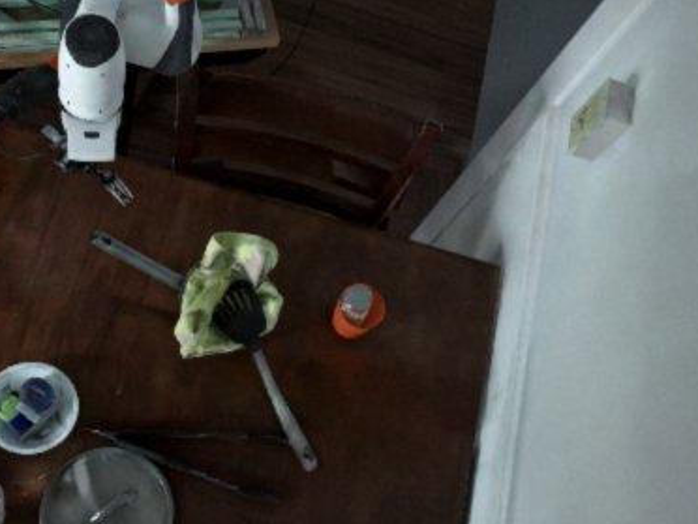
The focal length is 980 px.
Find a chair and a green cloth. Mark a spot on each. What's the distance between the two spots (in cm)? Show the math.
Chair: pixel (351, 128), depth ≈ 162.2 cm
Green cloth: pixel (199, 290), depth ≈ 150.9 cm
Offset in the image plane ≈ 35.6 cm
Depth offset = 162.2 - 150.9 = 11.3 cm
Distance = sqrt(offset in the image plane^2 + depth offset^2) = sqrt(35.6^2 + 11.3^2) = 37.4 cm
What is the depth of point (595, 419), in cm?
124.7
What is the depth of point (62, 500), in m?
1.428
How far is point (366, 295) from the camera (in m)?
1.542
